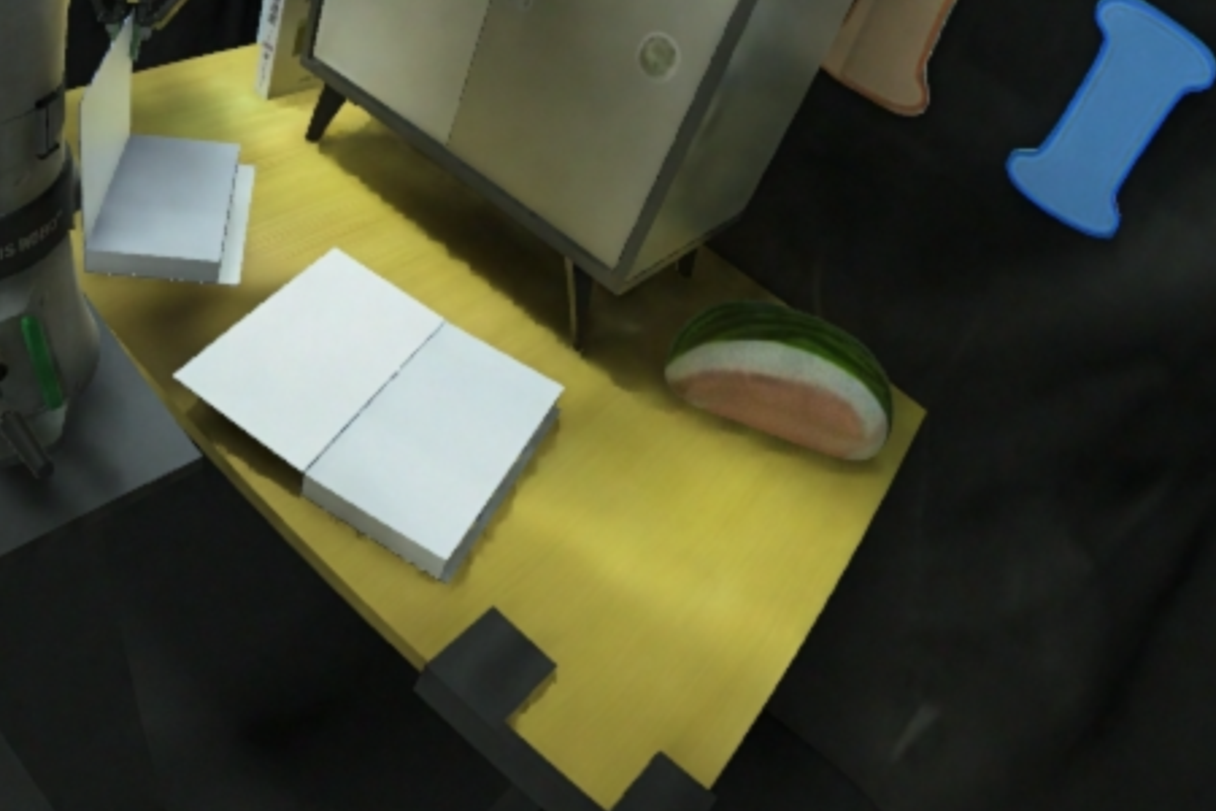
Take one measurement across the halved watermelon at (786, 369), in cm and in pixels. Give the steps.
Actual size ≈ 14.8 cm
Opposite edges: (764, 431), (808, 313)
Size in the image = √((808 − 764)² + (431 − 313)²) = 126 px
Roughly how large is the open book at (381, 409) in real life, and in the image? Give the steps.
Actual size ≈ 30.8 cm
Opposite edges: (240, 321), (508, 489)
Size in the image = √((508 − 240)² + (489 − 321)²) = 316 px
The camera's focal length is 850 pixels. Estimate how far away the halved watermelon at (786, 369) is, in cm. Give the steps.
Distance from the camera = focal length × actual size / size in the image = 850 × 14.8 / 126 = 99.8 cm
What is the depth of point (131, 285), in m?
0.850
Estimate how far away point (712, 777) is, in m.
0.646
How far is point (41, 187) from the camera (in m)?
0.371
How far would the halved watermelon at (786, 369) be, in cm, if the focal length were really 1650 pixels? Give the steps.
Distance from the camera = focal length × actual size / size in the image = 1650 × 14.8 / 126 = 193.8 cm
